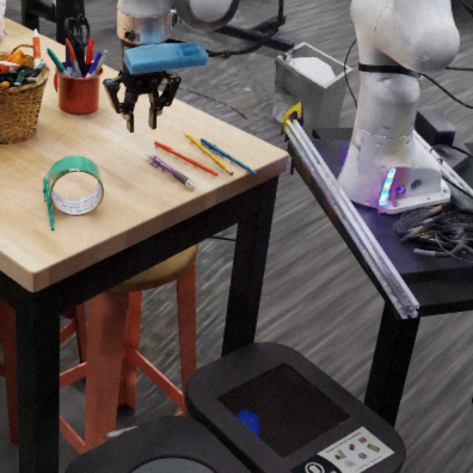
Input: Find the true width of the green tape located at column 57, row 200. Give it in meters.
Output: 0.08 meters.
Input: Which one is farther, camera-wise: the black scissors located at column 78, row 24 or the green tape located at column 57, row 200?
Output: The black scissors.
